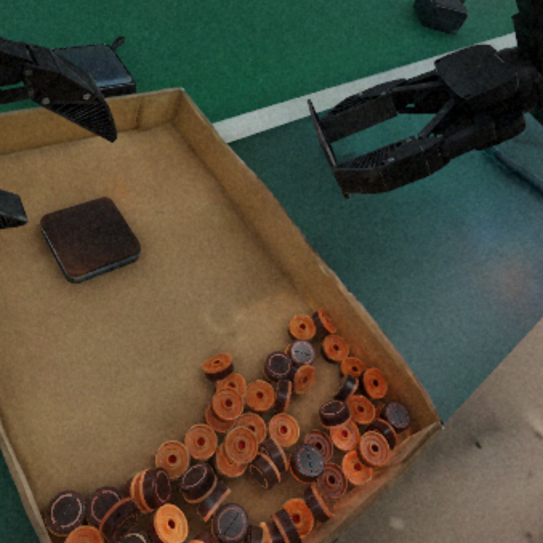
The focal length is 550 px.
Query: distance camera the short cylinder at pixel <295, 351>
Result: Close to 0.528 meters.
Query: Let me know whether point <524, 508> is farther from the camera than 3 meters. True or false?
Result: false
Query: I'd like the distance from the camera to point <175, 333>.
Result: 0.511 meters or so.
Query: I'm wondering how far point <524, 508> is from the short cylinder at pixel <295, 351>.
Result: My estimate is 1.135 meters.
Query: Calculate the distance from point <410, 487> to point <175, 333>.
Result: Just about 0.999 meters.
Query: What's the depth to point <308, 390>?
Result: Looks like 0.520 meters.
